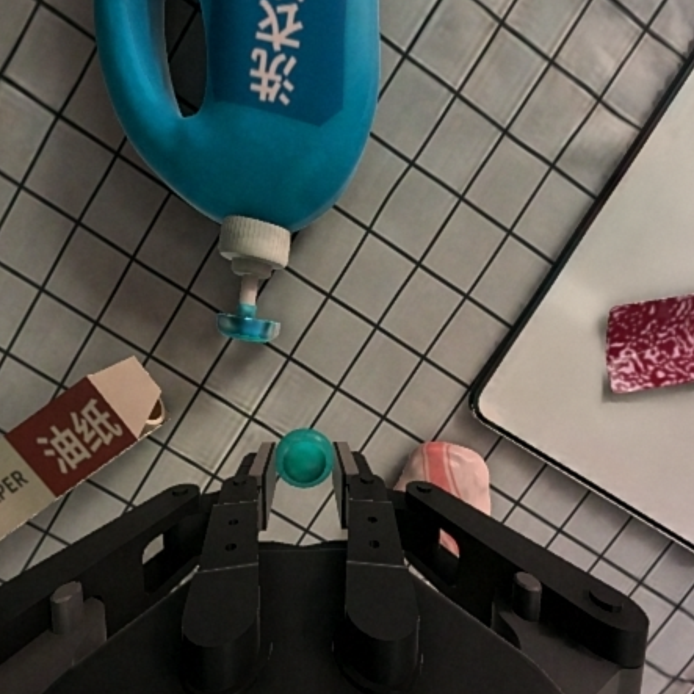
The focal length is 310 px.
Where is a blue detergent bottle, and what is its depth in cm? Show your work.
Location: (306, 68)
Opposite edges: (112, 108), (375, 108)
Size in pixels = 375 − 112 = 263 px
Real size ≈ 11.8 cm
Distance from the camera = focal length × real size ÷ size in pixels = 310 × 11.8 ÷ 263 = 13.9 cm
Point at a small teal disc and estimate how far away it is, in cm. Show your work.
Location: (295, 453)
Opposite edges: (304, 428), (304, 488)
Size in pixels = 488 − 428 = 60 px
Real size ≈ 2.9 cm
Distance from the camera = focal length × real size ÷ size in pixels = 310 × 2.9 ÷ 60 = 15.0 cm
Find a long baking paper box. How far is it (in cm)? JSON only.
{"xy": [27, 481], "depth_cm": 16.2}
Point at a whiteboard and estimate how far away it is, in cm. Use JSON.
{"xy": [658, 224], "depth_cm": 19.3}
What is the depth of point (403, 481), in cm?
19.7
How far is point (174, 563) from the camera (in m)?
0.096
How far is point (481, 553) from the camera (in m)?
0.078
